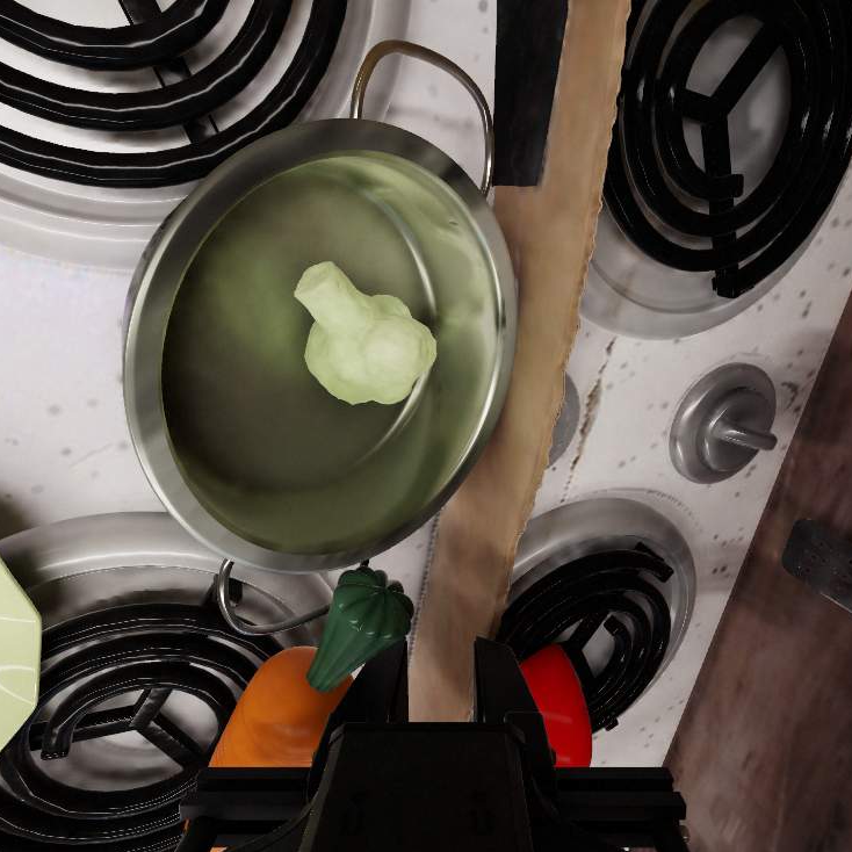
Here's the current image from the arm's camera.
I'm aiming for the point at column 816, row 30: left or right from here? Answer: Looks like right.
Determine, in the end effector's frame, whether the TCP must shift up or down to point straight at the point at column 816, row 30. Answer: Move the gripper up.
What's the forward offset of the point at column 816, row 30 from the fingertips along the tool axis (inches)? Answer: The point at column 816, row 30: 1.4 inches.
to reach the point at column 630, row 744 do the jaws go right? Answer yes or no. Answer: Yes.
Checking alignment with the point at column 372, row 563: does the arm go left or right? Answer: I'd say left.
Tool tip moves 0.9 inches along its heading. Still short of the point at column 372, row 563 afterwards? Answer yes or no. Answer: Yes.
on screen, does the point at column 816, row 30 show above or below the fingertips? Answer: The point at column 816, row 30 appears above the fingertips in the picture.
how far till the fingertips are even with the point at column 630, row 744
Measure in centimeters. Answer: About 12.1 centimeters.
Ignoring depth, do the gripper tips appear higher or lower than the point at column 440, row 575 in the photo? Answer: The gripper tips are lower in the photo.
